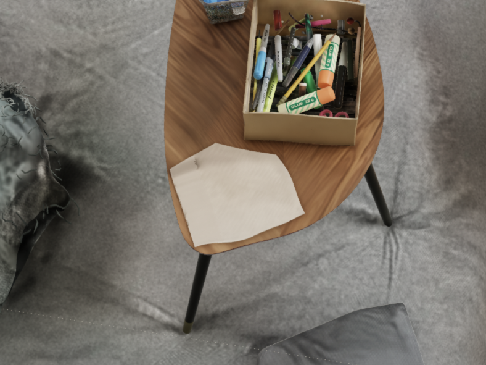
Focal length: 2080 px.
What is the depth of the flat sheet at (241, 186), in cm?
370.6
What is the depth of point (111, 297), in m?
4.048
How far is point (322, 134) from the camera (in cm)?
367.4
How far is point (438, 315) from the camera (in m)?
4.104
